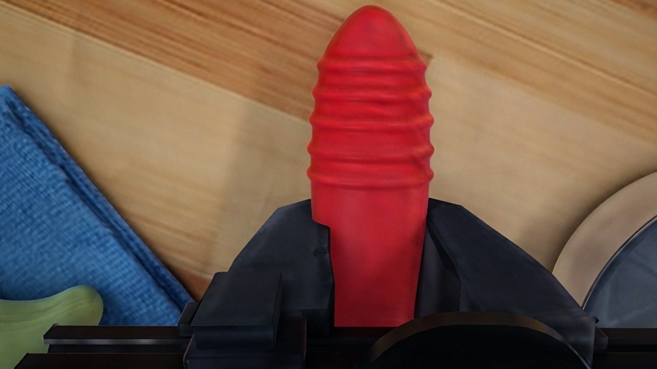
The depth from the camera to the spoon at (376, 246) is 9.3 centimeters.
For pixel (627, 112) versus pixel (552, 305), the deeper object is pixel (627, 112).
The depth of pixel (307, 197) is 15.1 centimeters.
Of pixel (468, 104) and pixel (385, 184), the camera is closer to pixel (385, 184).
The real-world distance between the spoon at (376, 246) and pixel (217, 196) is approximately 7.2 centimeters.
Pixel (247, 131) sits 14.5 centimeters from the camera.
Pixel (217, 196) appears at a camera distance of 15.1 centimeters.
